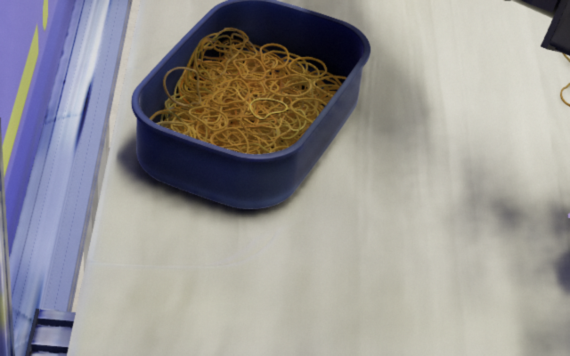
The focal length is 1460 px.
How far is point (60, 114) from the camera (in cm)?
146.6
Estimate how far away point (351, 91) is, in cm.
138.2
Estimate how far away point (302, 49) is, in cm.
146.4
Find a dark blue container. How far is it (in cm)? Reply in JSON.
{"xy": [326, 38], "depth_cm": 144.3}
